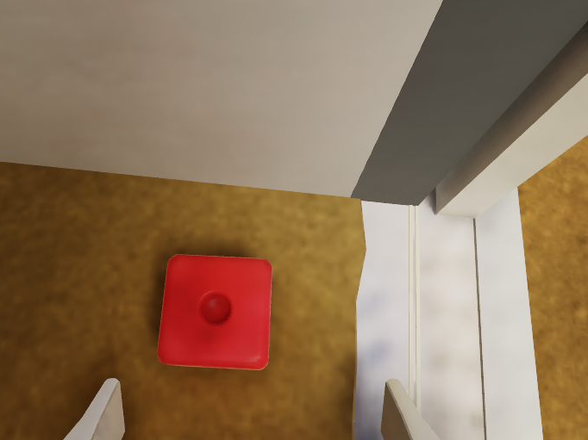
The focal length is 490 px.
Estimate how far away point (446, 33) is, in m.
0.104
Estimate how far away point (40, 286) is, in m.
0.185
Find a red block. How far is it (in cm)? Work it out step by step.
Position in the image: (211, 329)
Edge pixels: (212, 367), (218, 256)
Size in the image = sqrt((218 - 212)^2 + (367 - 256)^2) = 111 px
Actual size ≈ 3.3 cm
Depth = focal length * actual size / size in the image = 490 * 3.3 / 111 = 14.6 cm
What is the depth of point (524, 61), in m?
0.109
